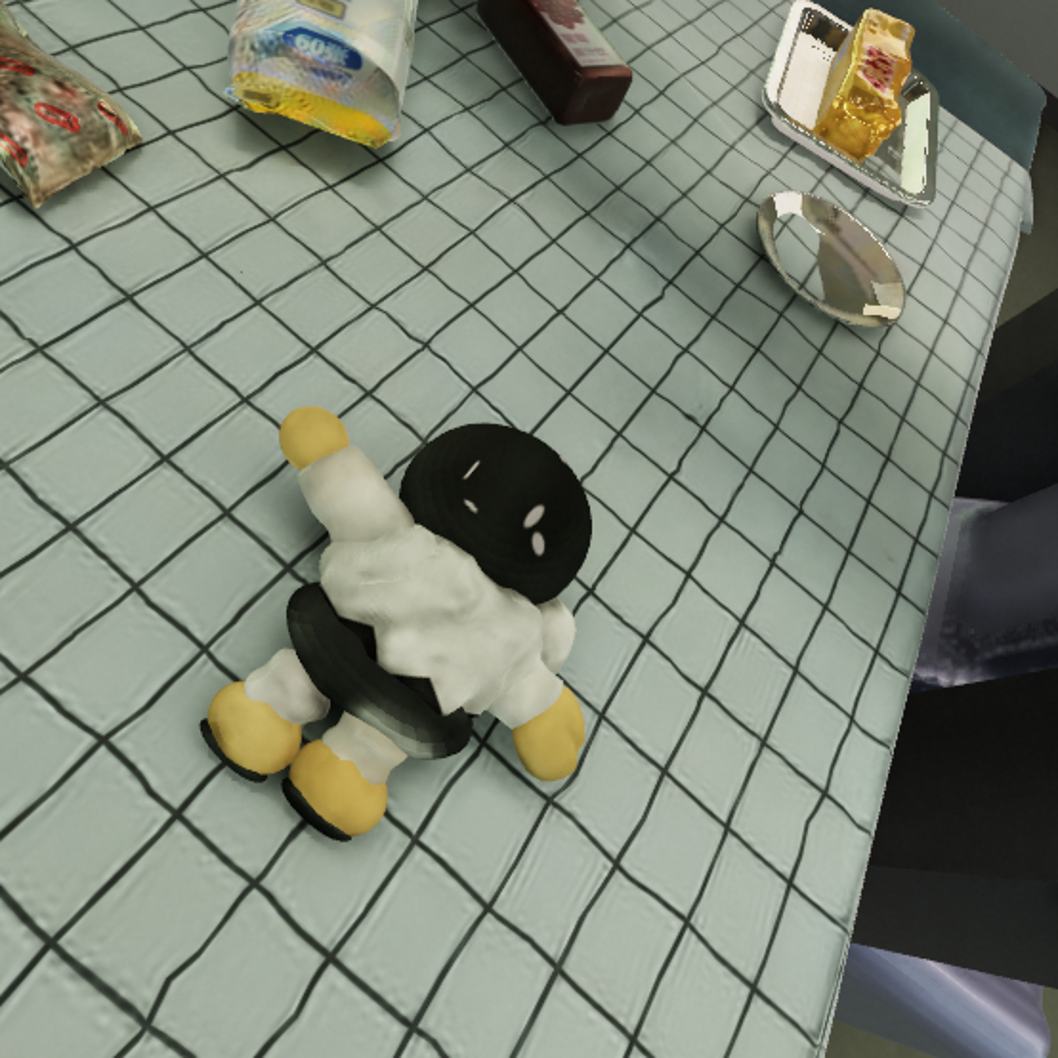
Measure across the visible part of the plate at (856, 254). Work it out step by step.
Physical span ~ 13.4 cm
Opposite edges: (767, 195), (894, 322)
Span in pixels = sqrt((894 - 767)**2 + (322 - 195)**2) = 180 px
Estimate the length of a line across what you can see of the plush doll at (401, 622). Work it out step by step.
Physical span ~ 13.2 cm
Opposite edges: (384, 811), (417, 452)
Span in pixels = sqrt((417 - 384)**2 + (811 - 452)**2) = 361 px
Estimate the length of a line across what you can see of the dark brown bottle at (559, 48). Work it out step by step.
Physical span ~ 6.0 cm
Opposite edges: (523, 76), (593, 23)
Span in pixels = sqrt((593 - 523)**2 + (76 - 23)**2) = 88 px
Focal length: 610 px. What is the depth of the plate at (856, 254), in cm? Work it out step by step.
Distance = focal length * physical span / span in pixels = 610 * 13.4 / 180 = 45.4 cm
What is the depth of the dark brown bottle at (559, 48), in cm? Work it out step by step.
Distance = focal length * physical span / span in pixels = 610 * 6.0 / 88 = 41.6 cm
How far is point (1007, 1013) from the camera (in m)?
0.647
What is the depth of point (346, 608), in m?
0.204
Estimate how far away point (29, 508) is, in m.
0.241
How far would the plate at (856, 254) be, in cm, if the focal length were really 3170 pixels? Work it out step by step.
Distance = focal length * physical span / span in pixels = 3170 * 13.4 / 180 = 236.0 cm
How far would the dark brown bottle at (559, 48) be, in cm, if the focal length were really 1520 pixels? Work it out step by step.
Distance = focal length * physical span / span in pixels = 1520 * 6.0 / 88 = 103.6 cm
